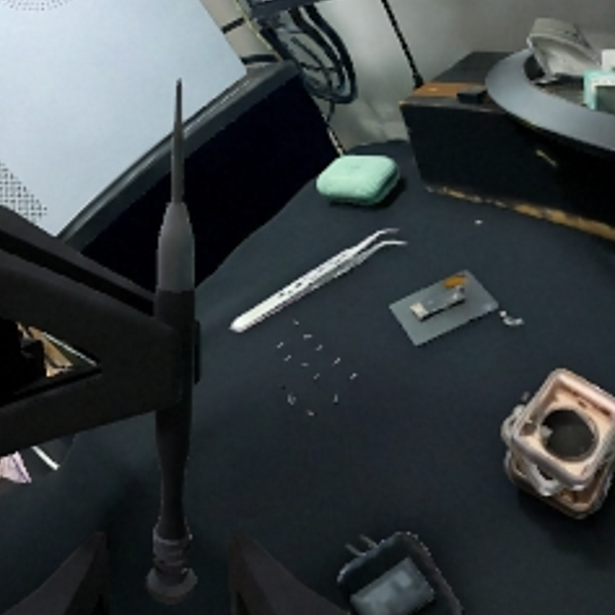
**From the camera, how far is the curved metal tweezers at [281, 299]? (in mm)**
~301 mm

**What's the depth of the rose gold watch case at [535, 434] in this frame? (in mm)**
~157 mm

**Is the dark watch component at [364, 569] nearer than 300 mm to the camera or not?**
Yes

